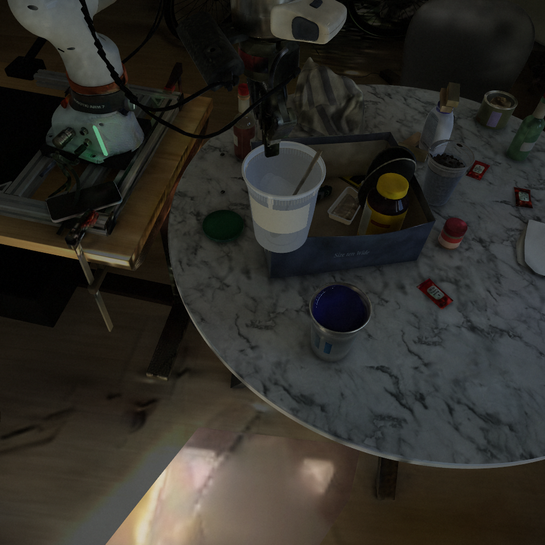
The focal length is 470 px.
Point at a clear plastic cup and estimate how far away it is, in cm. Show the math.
Position in the image: (441, 182)
Opposite edges: (427, 161), (458, 182)
Span in the image = sqrt((458 - 427)^2 + (182 - 161)^2) = 37 px
Physical span ≈ 8.0 cm
Depth = focal length * physical span / span in the image = 470 * 8.0 / 37 = 101.6 cm
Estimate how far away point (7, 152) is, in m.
1.116
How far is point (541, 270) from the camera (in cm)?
93.2
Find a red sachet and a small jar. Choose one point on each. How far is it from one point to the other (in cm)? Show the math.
Red sachet: at (434, 293), depth ≈ 89.0 cm
Small jar: at (451, 239), depth ≈ 93.9 cm
Gap across the image ≈ 11.8 cm
Depth gap = 93.9 - 89.0 = 4.9 cm
Total distance = sqrt(gap across the image^2 + depth gap^2) = sqrt(11.8^2 + 4.9^2) = 12.8 cm
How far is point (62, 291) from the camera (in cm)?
150.3
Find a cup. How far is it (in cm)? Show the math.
Position in the image: (325, 345)
Opposite edges: (309, 302), (357, 334)
Span in the image = sqrt((357 - 309)^2 + (334 - 302)^2) = 58 px
Physical span ≈ 9.3 cm
Depth = focal length * physical span / span in the image = 470 * 9.3 / 58 = 75.4 cm
